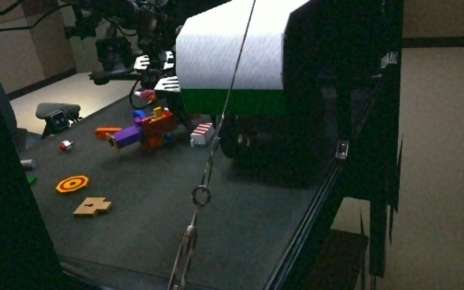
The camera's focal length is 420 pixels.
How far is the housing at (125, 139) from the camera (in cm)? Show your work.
Real span ≈ 7.6 cm
Opposite edges: (108, 144), (144, 134)
Apparent span = √((144 − 108)² + (144 − 134)²) = 37 px
Distance = focal length × real span ÷ apparent span = 420 × 7.6 ÷ 37 = 86.3 cm
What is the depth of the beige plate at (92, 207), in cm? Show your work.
Real span ≈ 5.8 cm
Opposite edges: (77, 207), (109, 207)
Apparent span = 109 − 77 = 32 px
Distance = focal length × real span ÷ apparent span = 420 × 5.8 ÷ 32 = 76.1 cm
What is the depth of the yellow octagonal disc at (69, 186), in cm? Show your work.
Real span ≈ 6.0 cm
Opposite edges: (59, 192), (87, 177)
Apparent span = √((87 − 59)² + (192 − 177)²) = 32 px
Distance = focal length × real span ÷ apparent span = 420 × 6.0 ÷ 32 = 78.8 cm
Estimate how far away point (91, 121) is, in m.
1.14
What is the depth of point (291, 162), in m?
0.79
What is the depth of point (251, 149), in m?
0.84
